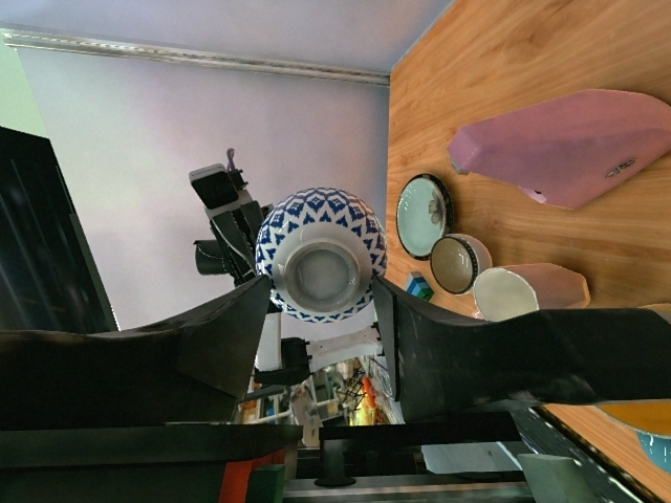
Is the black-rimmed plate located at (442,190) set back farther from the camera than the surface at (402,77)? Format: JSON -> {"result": false}
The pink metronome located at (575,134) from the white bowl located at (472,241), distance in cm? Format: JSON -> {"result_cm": 19.9}
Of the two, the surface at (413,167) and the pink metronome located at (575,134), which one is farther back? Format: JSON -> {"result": "surface at (413,167)"}
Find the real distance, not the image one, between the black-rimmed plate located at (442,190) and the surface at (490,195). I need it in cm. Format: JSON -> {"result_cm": 9.7}
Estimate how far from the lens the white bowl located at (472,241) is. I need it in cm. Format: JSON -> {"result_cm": 36.7}
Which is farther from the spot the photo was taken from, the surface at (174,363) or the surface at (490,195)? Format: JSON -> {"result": "surface at (490,195)"}
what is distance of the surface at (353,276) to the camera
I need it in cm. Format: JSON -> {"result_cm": 13.6}
